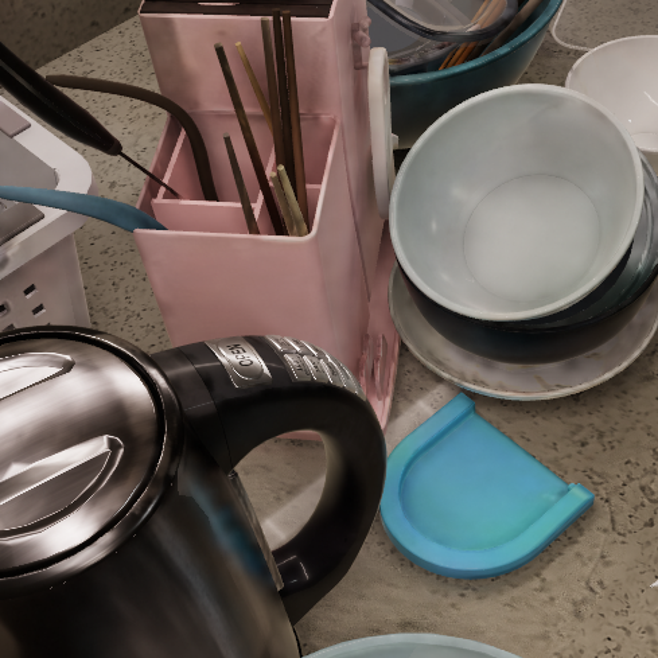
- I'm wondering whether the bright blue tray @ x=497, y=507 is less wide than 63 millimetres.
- No.
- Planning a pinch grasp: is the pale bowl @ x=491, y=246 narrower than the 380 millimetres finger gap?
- Yes.
